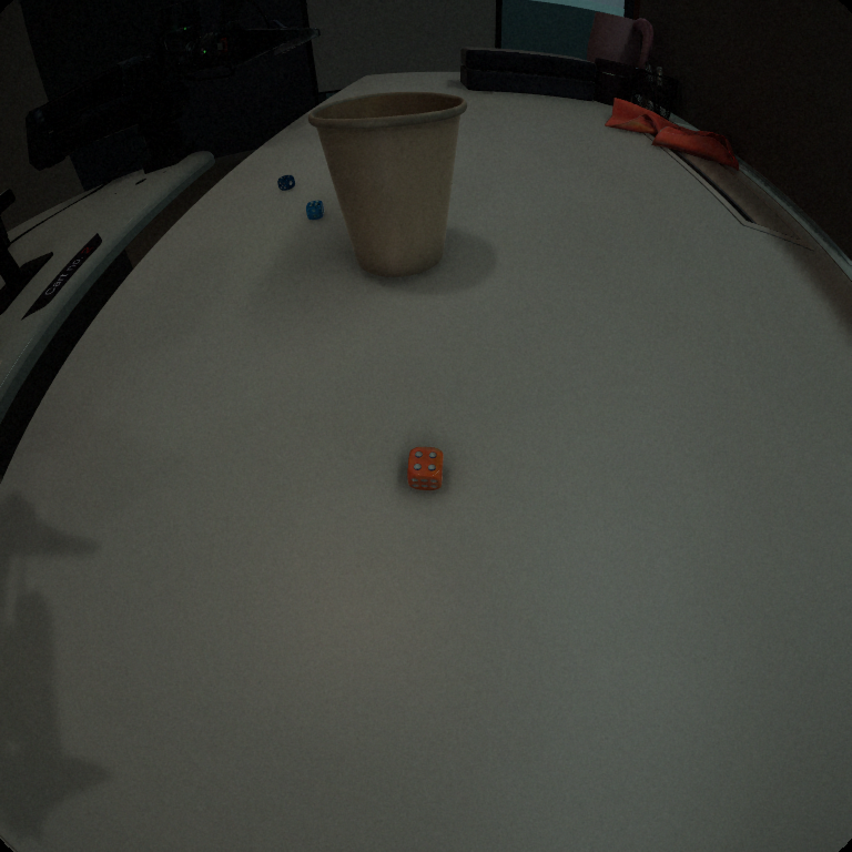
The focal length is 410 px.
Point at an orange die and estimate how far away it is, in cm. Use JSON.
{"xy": [421, 458], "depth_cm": 14.0}
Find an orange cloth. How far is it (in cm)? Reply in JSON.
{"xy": [691, 140], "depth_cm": 39.7}
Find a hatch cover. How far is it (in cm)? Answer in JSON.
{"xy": [709, 168], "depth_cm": 38.5}
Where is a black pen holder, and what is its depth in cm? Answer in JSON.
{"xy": [669, 110], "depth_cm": 54.4}
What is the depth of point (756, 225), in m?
0.286
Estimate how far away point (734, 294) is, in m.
0.215
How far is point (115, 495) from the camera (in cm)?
14.6
